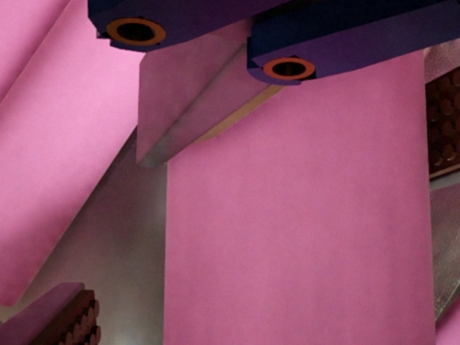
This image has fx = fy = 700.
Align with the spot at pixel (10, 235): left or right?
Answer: Left.
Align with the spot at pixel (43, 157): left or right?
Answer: Left.
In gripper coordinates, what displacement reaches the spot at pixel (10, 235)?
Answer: Left by 11.8 centimetres, down by 1.8 centimetres, forward by 15.6 centimetres.
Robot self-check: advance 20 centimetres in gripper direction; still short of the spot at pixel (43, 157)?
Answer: No.
